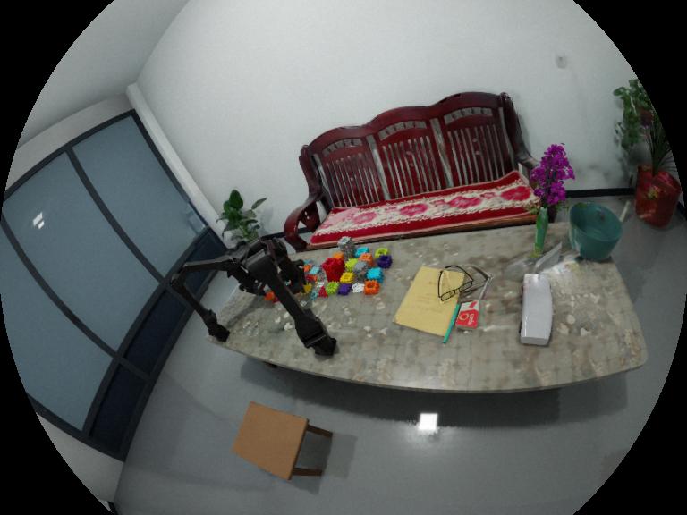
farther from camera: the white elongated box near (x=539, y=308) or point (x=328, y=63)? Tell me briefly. Point (x=328, y=63) is more distant.
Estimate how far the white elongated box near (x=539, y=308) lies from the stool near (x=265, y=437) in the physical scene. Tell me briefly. The distance is about 109.0 cm.
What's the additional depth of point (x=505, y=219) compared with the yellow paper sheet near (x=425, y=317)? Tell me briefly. 32.9 cm more distance.
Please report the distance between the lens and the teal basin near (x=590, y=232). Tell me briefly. I'd estimate 58.3 cm.
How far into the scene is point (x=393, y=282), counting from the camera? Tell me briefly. Looks like 90.2 cm.
